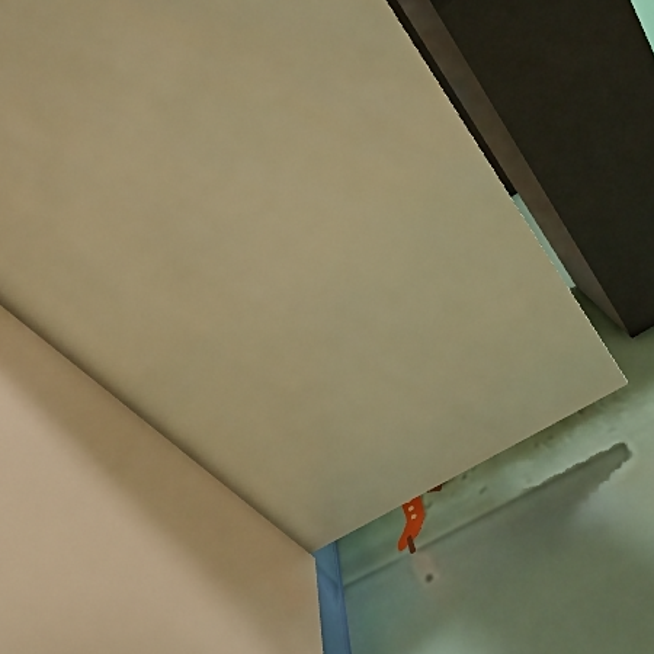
Which has the larger depth value, pixel x=66, y=378 or pixel x=352, y=131?
pixel x=66, y=378
Between pixel x=352, y=131 and pixel x=140, y=554, what's the distance? Report lengths in cm.
36.2
Tell me how far into the scene pixel x=253, y=31 sits, measured from the camera. Report lengths in cm.
36.2
Estimate depth: pixel x=478, y=96. Report lengths in cm.
54.7
